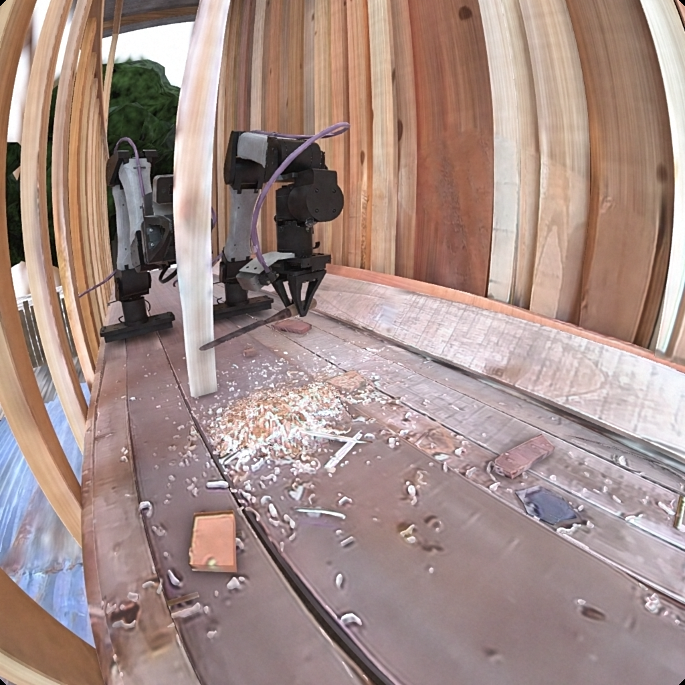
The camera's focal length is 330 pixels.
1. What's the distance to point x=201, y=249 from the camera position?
Somewhere near 386 millimeters.
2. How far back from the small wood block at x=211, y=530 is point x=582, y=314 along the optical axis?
Approximately 231 millimeters.
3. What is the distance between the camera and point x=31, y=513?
Estimated at 683 millimeters.
